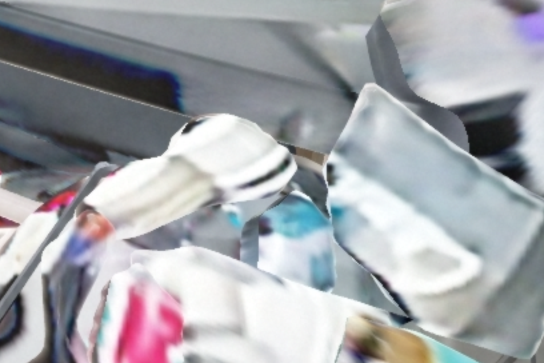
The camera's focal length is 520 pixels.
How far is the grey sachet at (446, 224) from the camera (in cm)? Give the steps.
Physical span ≈ 5.3 cm
Edges: (394, 304), (486, 164)
Span in pixels = sqrt((486 - 394)^2 + (304 - 164)^2) = 168 px
Depth = focal length * physical span / span in pixels = 520 * 5.3 / 168 = 16.4 cm
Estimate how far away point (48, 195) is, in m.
0.52
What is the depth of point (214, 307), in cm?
14.0
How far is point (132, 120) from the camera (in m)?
0.40
